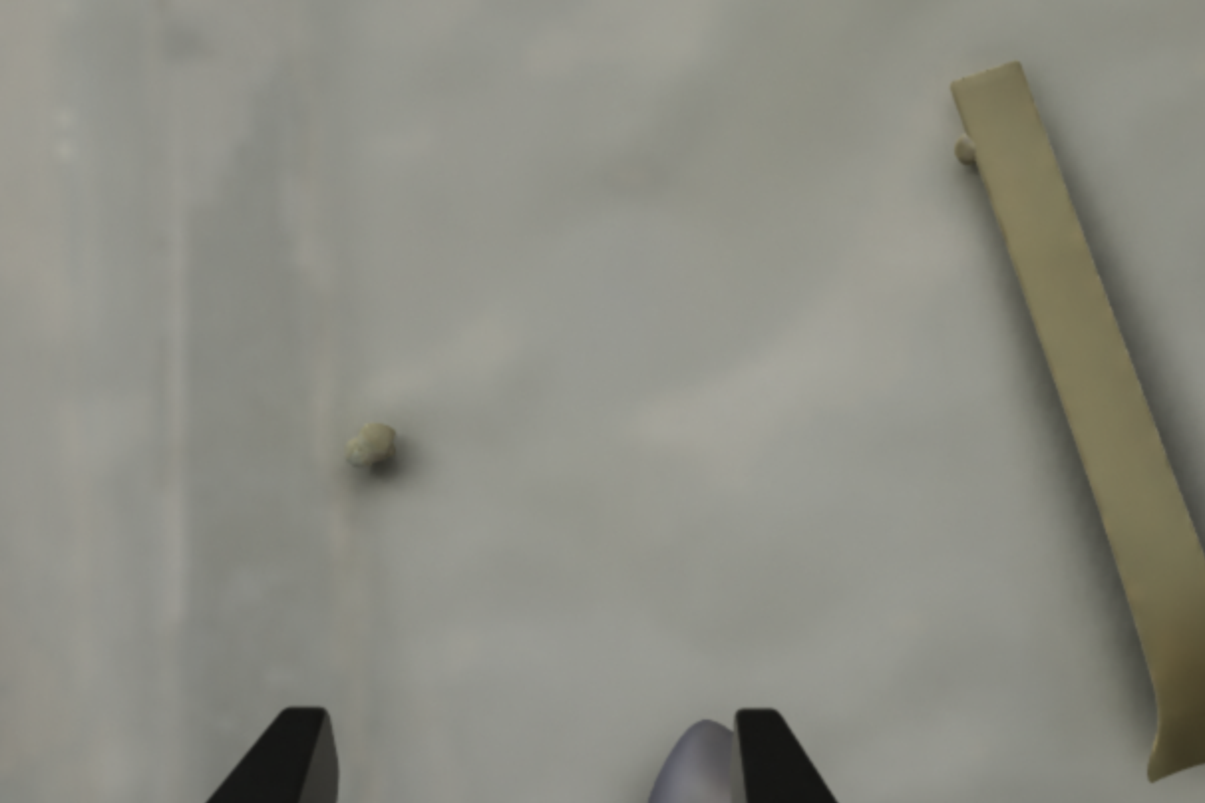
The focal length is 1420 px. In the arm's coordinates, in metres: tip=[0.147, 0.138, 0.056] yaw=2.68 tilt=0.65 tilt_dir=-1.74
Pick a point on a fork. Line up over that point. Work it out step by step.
Fork: pixel (1200, 690)
Going straight down, the gripper lands at: (677, 623)
Offset right in the picture ≈ 0.073 m
Offset up in the picture ≈ -0.005 m
Picture right, in the arm's axes = (cos(yaw), sin(yaw)) = (cos(2.68), sin(2.68)) = (-0.895, 0.445)
Picture up, in the arm's axes = (-sin(yaw), cos(yaw)) = (-0.445, -0.895)
Move = offset right × picture right + offset up × picture up = 0.073 × (-0.895, 0.445) + (-0.005) × (-0.445, -0.895) = (-0.063, 0.037) m
Goal = tip + move = (0.147, 0.138) + (-0.063, 0.037) = (0.084, 0.175) m
Distance to move = √((-0.063)² + 0.037²) = 0.073 m
Already lined up (within 0.02 m)? 0.073 ≥ 0.02, so no
